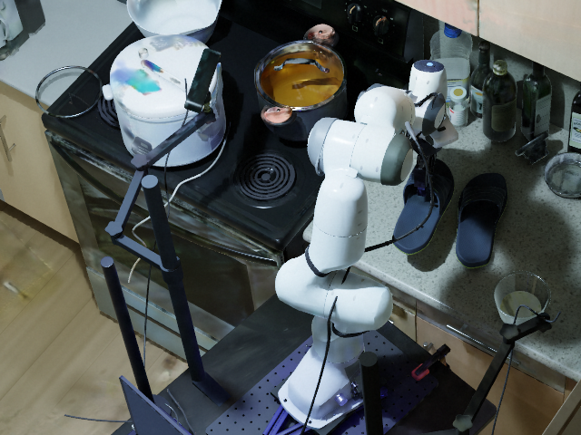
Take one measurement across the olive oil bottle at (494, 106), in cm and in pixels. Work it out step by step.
Actual span ≈ 8.4 cm
Edges: (482, 106), (516, 106)
Apparent span = 516 − 482 = 34 px
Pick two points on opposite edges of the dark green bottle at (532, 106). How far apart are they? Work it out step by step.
Actual span ≈ 6.9 cm
Edges: (522, 106), (549, 107)
Apparent span = √((549 − 522)² + (107 − 106)²) = 27 px
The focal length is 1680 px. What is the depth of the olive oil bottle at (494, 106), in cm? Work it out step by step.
Depth = focal length × actual span ÷ apparent span = 1680 × 8.4 ÷ 34 = 415.1 cm
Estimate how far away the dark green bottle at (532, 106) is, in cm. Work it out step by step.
Depth = focal length × actual span ÷ apparent span = 1680 × 6.9 ÷ 27 = 429.3 cm
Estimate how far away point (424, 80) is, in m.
3.761
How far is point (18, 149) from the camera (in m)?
4.843
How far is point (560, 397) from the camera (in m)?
3.982
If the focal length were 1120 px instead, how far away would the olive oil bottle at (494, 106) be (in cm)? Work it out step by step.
Depth = focal length × actual span ÷ apparent span = 1120 × 8.4 ÷ 34 = 276.7 cm
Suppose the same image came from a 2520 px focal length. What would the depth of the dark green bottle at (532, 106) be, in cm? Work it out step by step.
Depth = focal length × actual span ÷ apparent span = 2520 × 6.9 ÷ 27 = 644.0 cm
